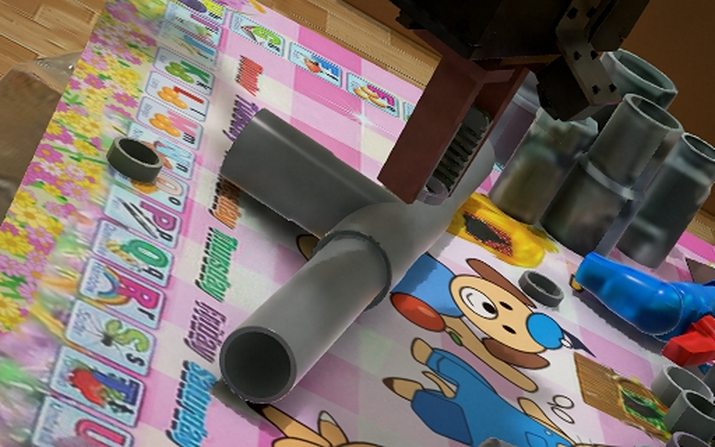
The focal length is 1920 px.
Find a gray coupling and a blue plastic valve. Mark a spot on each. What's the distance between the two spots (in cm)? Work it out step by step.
Gray coupling: pixel (518, 200), depth ≈ 105.1 cm
Blue plastic valve: pixel (616, 288), depth ≈ 99.0 cm
Gap in the image plane ≈ 6.5 cm
Depth gap = 105.1 − 99.0 = 6.1 cm
Straight-line distance = √(gap in the image plane² + depth gap²) = √(6.5² + 6.1²) = 8.9 cm
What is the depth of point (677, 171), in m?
1.08
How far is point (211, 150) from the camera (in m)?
0.92
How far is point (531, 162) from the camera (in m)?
1.04
